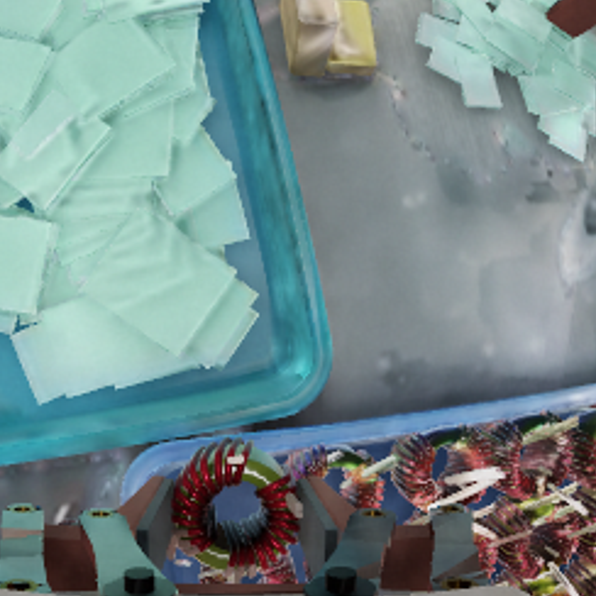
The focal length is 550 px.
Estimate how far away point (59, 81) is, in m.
0.249
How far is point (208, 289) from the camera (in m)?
0.257
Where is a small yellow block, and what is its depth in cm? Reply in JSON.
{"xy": [345, 28], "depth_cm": 26.4}
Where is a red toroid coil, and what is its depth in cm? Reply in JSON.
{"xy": [208, 479], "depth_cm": 16.9}
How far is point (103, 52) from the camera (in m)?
0.248
